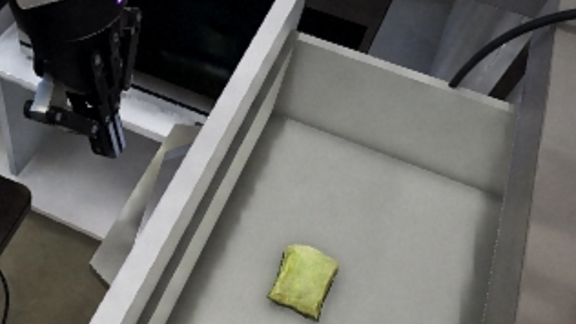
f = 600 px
The range from the camera to the yellow sponge @ [314, 266] is 23.1 inches.
Of the spot at pixel [409, 177] and the spot at pixel [558, 204], the one with the larger depth is the spot at pixel [409, 177].
The spot at pixel [305, 284] is at a depth of 22.5 inches.
